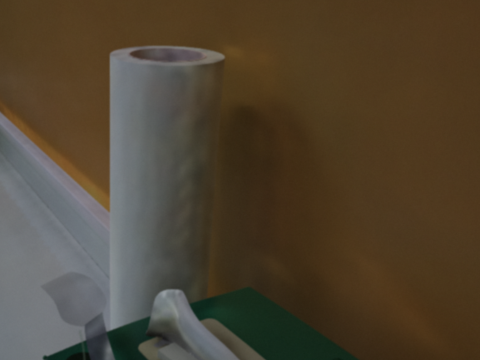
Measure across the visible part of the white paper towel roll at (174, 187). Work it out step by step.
True size ≈ 5.5 cm
Edge pixels: (110, 187), (214, 187)
Size in pixels = 214 - 110 = 104 px
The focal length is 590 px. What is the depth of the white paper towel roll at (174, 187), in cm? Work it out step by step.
Depth = focal length · true size / size in pixels = 590 · 5.5 / 104 = 31.2 cm
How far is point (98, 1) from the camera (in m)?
0.516
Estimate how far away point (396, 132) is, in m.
0.252
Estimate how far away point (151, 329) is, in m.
0.229
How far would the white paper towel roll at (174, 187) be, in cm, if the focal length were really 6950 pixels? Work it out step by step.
Depth = focal length · true size / size in pixels = 6950 · 5.5 / 104 = 367.5 cm
